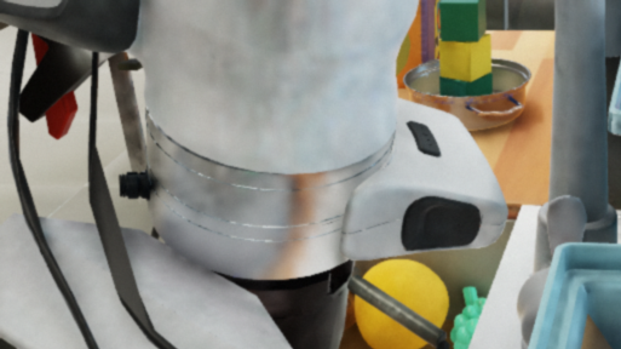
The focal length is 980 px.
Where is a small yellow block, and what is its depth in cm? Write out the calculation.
Position in the image: (456, 55)
Endpoints: (439, 57), (491, 57)
Size in the image = 491 − 439 = 52 px
Actual size ≈ 4.0 cm
Depth = focal length × actual size ÷ size in the image = 980 × 4.0 ÷ 52 = 75.4 cm
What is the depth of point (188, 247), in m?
0.340
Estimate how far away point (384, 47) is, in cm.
30.1
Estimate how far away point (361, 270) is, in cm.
68.8
